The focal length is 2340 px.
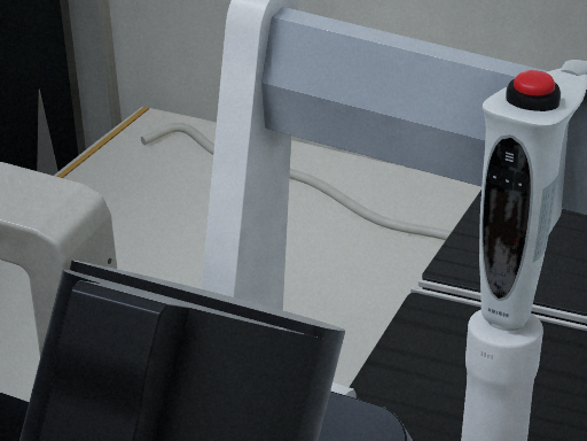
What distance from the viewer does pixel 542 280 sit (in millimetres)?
1226

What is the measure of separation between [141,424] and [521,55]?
42.36 inches

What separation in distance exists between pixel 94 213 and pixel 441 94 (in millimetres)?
143

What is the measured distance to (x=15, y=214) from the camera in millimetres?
905

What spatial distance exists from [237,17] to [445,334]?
11.92 inches

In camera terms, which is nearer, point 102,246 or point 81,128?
point 102,246

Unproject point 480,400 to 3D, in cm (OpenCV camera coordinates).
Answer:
(7.2, 6.9, 90.1)

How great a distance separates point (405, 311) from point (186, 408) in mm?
779

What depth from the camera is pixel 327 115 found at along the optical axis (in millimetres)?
942

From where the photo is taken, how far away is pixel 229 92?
0.952 metres

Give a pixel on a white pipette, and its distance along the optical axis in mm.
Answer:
[521, 109], 846 mm

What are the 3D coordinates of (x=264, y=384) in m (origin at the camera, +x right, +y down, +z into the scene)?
(-0.005, 0.031, 0.437)

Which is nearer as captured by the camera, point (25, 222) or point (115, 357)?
point (115, 357)

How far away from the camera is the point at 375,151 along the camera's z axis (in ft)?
3.083

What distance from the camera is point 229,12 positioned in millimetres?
942

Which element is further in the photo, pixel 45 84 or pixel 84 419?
pixel 45 84

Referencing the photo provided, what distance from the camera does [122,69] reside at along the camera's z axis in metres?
1.639

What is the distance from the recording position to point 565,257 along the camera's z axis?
1241 mm
